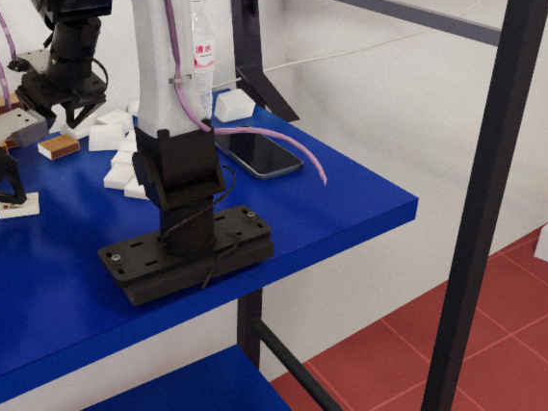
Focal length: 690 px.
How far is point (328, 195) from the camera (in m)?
0.996
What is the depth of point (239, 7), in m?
1.244
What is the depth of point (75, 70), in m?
0.939
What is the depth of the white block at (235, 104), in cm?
119.0
